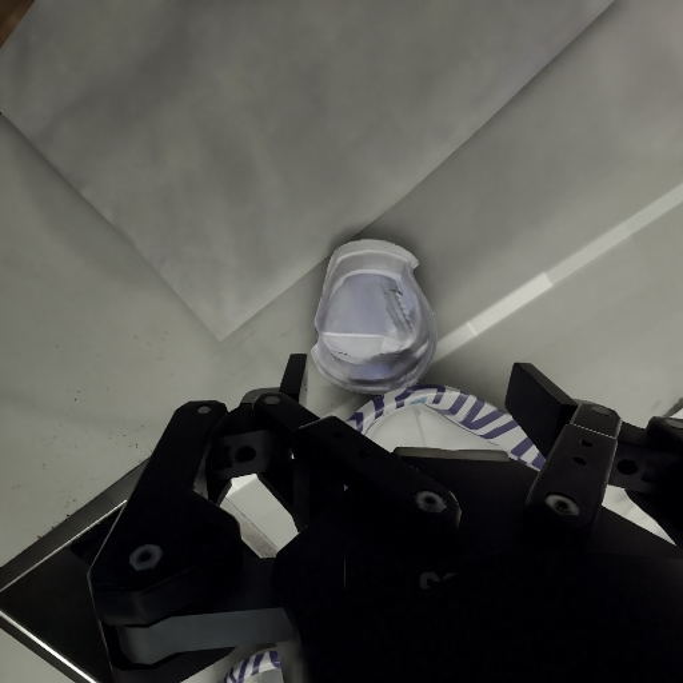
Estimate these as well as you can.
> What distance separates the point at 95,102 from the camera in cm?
20.1 cm.
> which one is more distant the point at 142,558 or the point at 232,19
The point at 232,19.
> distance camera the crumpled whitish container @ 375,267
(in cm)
21.9 cm.
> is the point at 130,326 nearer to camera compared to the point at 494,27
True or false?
False.
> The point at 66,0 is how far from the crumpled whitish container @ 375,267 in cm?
19.5 cm.
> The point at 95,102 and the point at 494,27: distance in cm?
20.3 cm.
